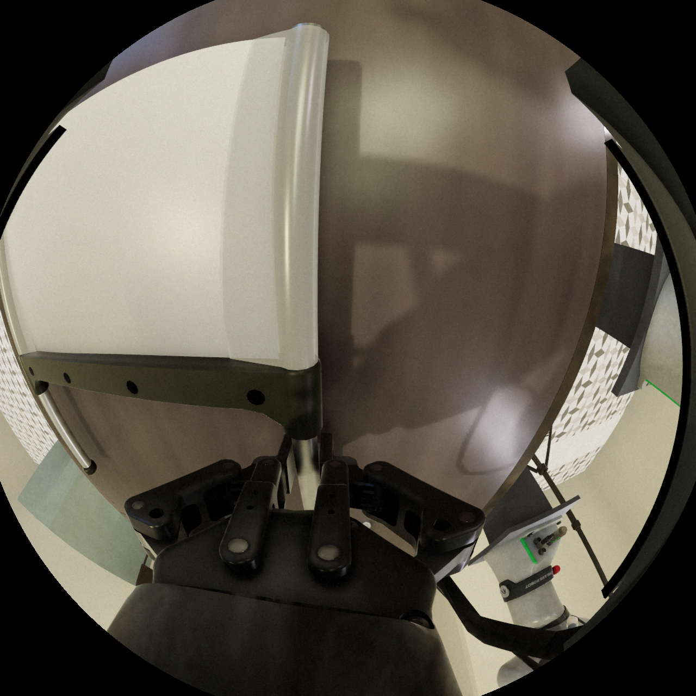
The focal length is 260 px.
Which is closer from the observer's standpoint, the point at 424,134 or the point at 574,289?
the point at 424,134

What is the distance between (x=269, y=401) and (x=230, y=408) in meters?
0.020

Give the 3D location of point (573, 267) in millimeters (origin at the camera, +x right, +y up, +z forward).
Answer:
(149, 53, 117)

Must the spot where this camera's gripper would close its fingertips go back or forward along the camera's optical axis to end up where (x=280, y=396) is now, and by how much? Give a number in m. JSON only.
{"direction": "back", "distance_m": 0.052}

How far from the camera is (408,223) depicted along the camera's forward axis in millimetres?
106

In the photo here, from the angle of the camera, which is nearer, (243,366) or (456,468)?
(243,366)

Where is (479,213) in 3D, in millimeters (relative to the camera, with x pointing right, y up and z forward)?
(65, 67, 104)

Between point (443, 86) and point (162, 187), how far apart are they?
0.439 ft

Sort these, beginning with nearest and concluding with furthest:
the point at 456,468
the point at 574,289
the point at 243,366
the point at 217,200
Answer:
1. the point at 217,200
2. the point at 243,366
3. the point at 574,289
4. the point at 456,468

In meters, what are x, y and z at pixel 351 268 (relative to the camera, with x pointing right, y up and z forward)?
(0.002, 0.036, 0.114)

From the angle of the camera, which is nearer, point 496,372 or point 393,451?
point 496,372

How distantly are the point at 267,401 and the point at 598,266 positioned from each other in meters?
0.231

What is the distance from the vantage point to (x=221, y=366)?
96 millimetres

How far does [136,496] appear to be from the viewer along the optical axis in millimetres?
62

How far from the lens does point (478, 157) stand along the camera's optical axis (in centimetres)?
9.0

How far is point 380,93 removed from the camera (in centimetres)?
7.5

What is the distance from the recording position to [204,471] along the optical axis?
0.302 feet

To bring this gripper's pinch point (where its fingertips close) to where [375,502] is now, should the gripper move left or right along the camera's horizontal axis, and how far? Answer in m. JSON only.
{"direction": "right", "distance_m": 0.037}

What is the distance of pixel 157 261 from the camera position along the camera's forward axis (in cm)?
7.9

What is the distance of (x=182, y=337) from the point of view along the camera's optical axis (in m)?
0.097

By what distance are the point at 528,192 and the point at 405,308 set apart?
0.325 ft

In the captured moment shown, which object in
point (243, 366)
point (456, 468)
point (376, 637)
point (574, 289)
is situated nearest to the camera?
point (376, 637)

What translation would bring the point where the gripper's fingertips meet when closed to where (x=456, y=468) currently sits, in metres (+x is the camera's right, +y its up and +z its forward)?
(0.120, -0.043, 0.040)

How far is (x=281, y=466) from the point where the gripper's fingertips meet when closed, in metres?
0.041

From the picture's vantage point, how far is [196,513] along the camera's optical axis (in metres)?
0.082

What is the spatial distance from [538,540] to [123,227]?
2.415ft

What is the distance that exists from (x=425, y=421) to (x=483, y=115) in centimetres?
18.8
